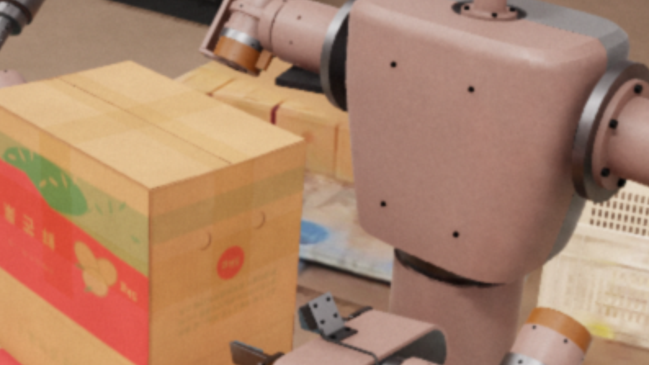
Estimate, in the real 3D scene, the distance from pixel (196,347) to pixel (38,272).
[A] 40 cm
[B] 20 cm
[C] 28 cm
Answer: [B]
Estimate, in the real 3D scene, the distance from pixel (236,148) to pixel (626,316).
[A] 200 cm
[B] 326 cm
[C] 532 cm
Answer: [A]
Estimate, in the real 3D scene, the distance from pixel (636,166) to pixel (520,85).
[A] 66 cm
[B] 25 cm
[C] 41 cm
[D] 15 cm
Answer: [D]
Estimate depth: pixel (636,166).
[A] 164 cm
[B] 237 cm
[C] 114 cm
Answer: [C]
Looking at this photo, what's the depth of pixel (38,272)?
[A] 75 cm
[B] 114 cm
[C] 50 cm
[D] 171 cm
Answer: [B]
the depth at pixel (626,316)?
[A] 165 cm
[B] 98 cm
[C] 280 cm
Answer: [C]
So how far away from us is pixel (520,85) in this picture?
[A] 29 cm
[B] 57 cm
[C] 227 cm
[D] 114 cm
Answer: [D]
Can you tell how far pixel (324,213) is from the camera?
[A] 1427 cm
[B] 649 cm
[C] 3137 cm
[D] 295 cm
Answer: [D]
